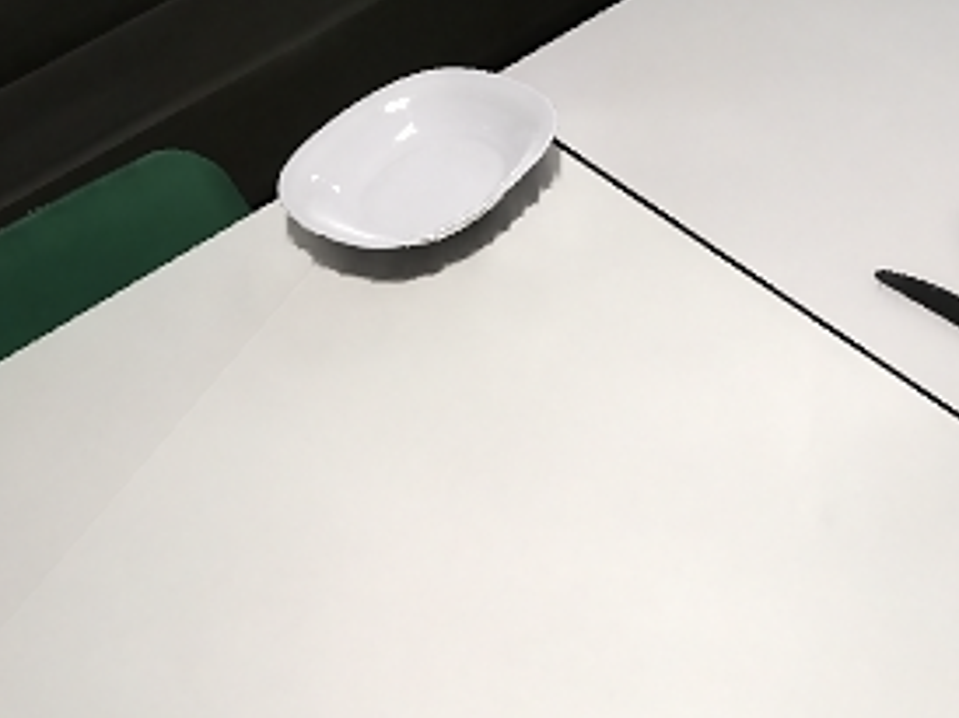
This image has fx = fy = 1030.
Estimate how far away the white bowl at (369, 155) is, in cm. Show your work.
Actual size ≈ 21.2 cm
Edge pixels: (311, 230), (528, 86)
Size in the image = √((528 − 311)² + (230 − 86)²) = 260 px
Distance = focal length × actual size ÷ size in the image = 1030 × 21.2 ÷ 260 = 84.0 cm
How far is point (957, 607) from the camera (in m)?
0.502
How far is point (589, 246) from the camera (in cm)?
74.5
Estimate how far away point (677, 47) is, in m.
0.883
